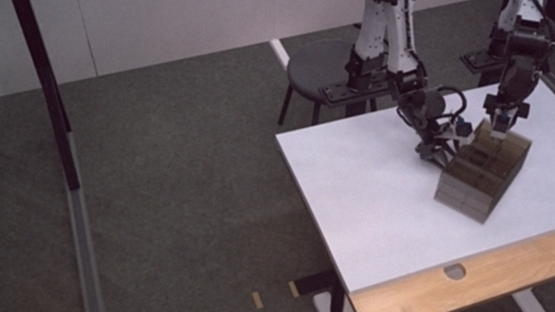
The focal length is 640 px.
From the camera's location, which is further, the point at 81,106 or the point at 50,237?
the point at 81,106

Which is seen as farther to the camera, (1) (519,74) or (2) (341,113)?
(2) (341,113)

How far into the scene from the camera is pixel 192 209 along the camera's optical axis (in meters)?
2.344

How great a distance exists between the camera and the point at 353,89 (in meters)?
1.785

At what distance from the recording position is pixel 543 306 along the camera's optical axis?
2.068 metres

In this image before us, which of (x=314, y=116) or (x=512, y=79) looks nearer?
(x=512, y=79)

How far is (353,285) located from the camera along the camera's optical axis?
139.4 cm

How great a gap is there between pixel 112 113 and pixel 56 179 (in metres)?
0.397

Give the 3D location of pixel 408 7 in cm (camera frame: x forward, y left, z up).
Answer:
(145.5, -29.8, 34.0)

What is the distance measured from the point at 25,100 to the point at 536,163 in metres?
2.077

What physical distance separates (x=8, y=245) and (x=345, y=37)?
1.743 m

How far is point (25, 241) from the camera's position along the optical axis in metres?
2.246

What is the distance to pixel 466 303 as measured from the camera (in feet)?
4.556

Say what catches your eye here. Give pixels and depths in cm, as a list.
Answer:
- clear brown box [483,167]: 149.5 cm

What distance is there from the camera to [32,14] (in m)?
2.161

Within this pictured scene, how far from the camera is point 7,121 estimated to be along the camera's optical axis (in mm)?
2662

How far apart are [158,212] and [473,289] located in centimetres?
126.9

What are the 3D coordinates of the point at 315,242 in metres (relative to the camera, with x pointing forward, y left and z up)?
(2.243, -0.134, -0.303)
